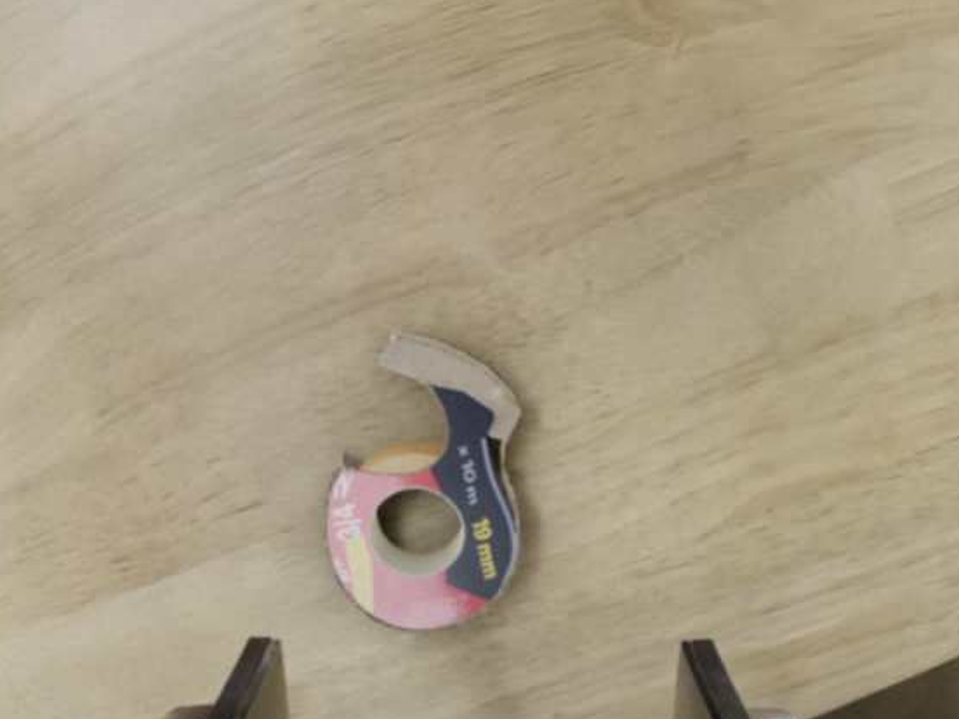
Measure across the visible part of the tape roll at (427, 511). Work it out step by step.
True size: about 8.8 cm
Edge pixels: (385, 625), (484, 361)
Size in pixels = sqrt((484 - 385)^2 + (625 - 361)^2) = 282 px
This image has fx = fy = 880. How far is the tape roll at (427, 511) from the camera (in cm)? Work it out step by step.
Depth = focal length * true size / size in pixels = 880 * 8.8 / 282 = 27.5 cm
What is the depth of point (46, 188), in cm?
25.1
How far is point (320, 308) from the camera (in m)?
0.265
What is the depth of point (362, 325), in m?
0.266
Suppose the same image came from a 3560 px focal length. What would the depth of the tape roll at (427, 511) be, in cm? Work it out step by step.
Depth = focal length * true size / size in pixels = 3560 * 8.8 / 282 = 111.1 cm
